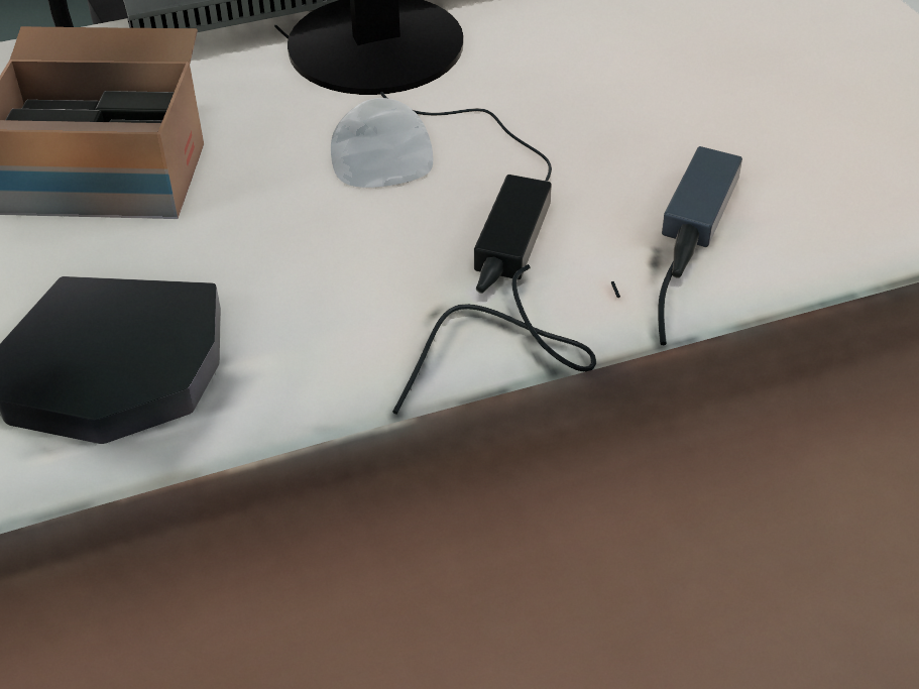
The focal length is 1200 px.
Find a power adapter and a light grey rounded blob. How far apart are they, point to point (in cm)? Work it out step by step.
Power adapter: at (702, 175), depth ~ 111.8 cm
Light grey rounded blob: at (367, 145), depth ~ 120.0 cm
Offset across the image ~ 31.8 cm
Depth offset = 120.0 - 111.8 = 8.2 cm
Distance = sqrt(offset across the image**2 + depth offset**2) = sqrt(31.8**2 + 8.2**2) = 32.8 cm
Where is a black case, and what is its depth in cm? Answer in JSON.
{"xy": [120, 355], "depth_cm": 95.9}
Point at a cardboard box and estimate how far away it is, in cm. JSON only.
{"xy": [62, 88], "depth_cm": 119.1}
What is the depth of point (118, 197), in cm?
112.3
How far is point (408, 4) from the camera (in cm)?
141.3
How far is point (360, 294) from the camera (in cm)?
104.8
